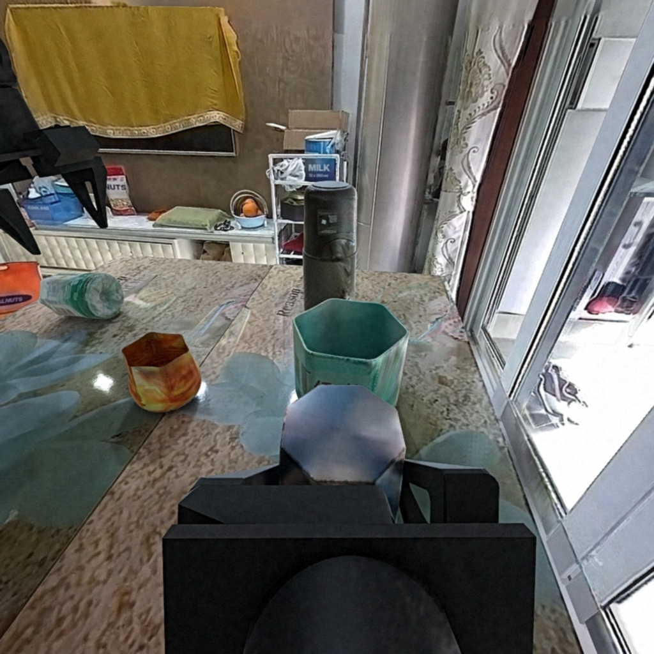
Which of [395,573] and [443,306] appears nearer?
[395,573]

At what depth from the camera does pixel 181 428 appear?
0.312 meters

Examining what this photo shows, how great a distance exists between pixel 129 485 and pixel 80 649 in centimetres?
10.0

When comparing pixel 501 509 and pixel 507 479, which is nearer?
pixel 501 509

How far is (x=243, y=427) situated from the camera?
314 mm

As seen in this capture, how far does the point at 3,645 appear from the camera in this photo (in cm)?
18.4

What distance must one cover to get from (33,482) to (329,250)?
369 millimetres

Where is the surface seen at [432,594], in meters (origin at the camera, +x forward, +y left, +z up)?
(0.087, -0.028, -0.072)

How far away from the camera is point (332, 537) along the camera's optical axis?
8.8 cm

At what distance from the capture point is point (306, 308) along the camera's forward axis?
489 mm

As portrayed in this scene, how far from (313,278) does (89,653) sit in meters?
0.383

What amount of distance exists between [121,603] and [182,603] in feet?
0.563

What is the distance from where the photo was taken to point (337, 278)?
442 mm

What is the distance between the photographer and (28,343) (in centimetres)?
42.2

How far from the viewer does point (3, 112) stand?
1.060 ft

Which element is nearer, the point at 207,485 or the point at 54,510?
the point at 207,485

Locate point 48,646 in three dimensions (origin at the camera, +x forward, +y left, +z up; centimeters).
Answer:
(18.4, 15.9, -18.2)
